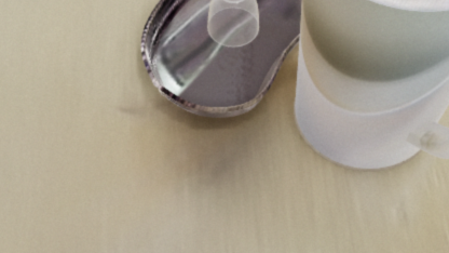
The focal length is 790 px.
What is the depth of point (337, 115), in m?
0.56
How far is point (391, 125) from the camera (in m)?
0.55
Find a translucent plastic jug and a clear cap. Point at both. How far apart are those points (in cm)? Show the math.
Translucent plastic jug: pixel (351, 119), depth ≈ 55.8 cm
Clear cap: pixel (233, 11), depth ≈ 66.6 cm
Difference across the image ≈ 11.3 cm
Depth difference = 66.6 - 55.8 = 10.8 cm
Total distance = sqrt(difference across the image^2 + depth difference^2) = sqrt(11.3^2 + 10.8^2) = 15.6 cm
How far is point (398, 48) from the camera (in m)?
0.47
